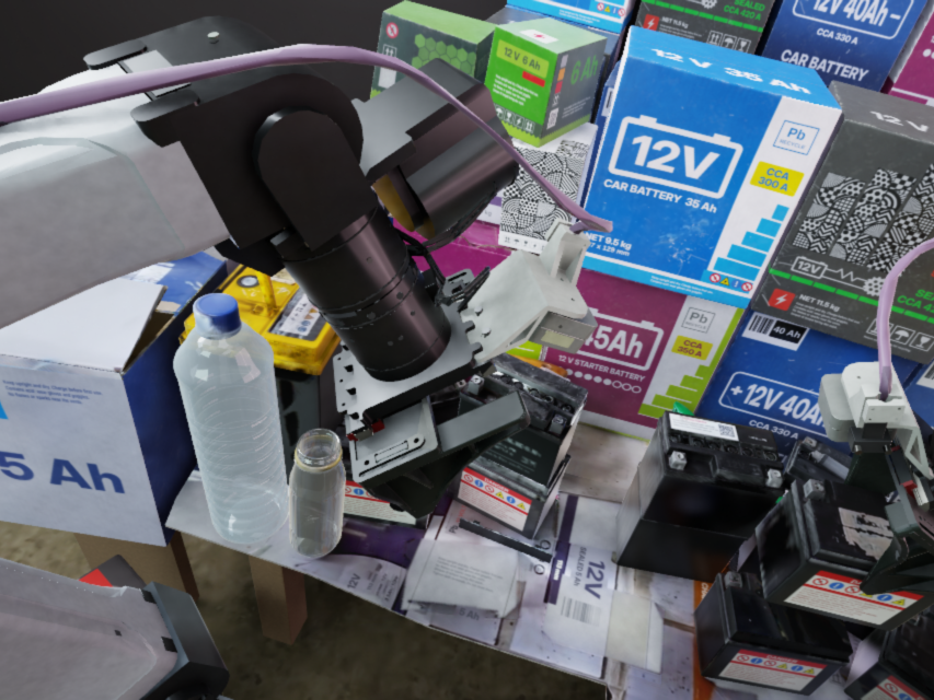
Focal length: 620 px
<question>Find the true width of the black battery near column 731, row 487. In millimetres, please. Tell me briefly.</question>
<answer>138 mm</answer>
<question>Camera distance of the black battery near column 731, row 487 (millimetres)? Tell me briefly.</question>
<answer>570 mm.</answer>
<question>What depth does the camera see the clear water bottle near column 230, row 376 at (millimetres)? Tell me briefly.</question>
<answer>Estimated at 496 mm.</answer>
